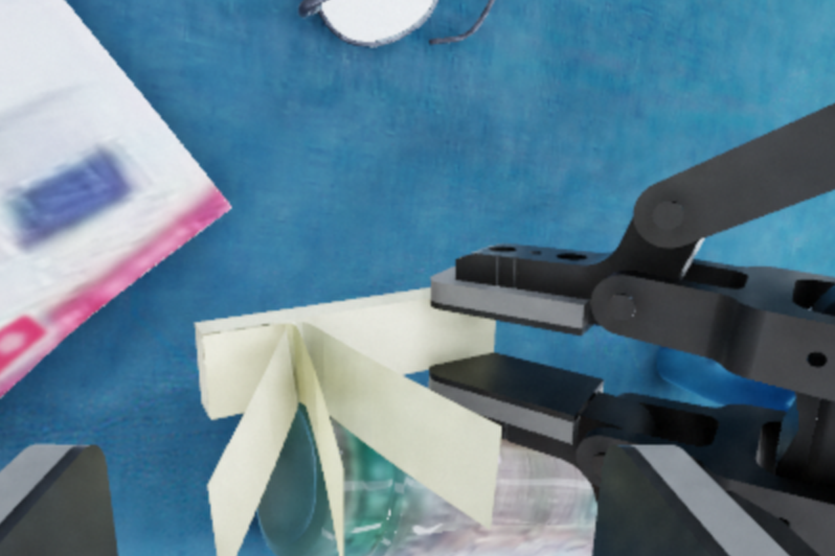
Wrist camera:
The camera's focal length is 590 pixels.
What is the current distance between the fingertips and the yellow sticky notes seen at (433, 426) (cm)?
Answer: Estimated at 3.2 cm.
What is the current distance between the fingertips and the spot at pixel (454, 486) (cm)?
Answer: Estimated at 3.2 cm.
